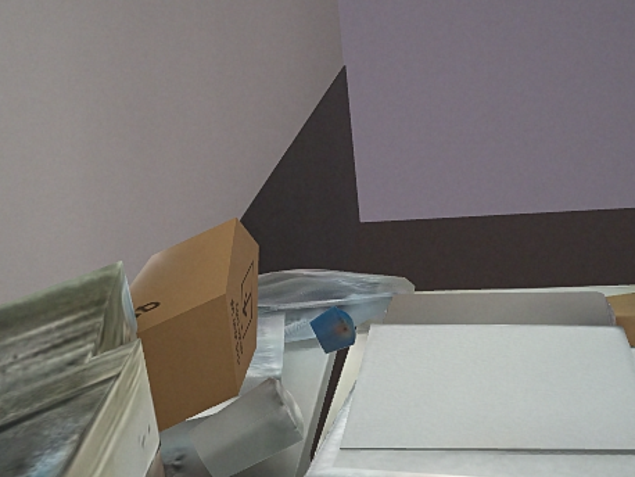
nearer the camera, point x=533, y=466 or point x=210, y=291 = point x=533, y=466
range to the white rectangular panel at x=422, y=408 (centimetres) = 63
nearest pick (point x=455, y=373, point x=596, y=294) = point x=455, y=373
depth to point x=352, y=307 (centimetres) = 102
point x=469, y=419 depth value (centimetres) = 61
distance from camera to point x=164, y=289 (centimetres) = 74
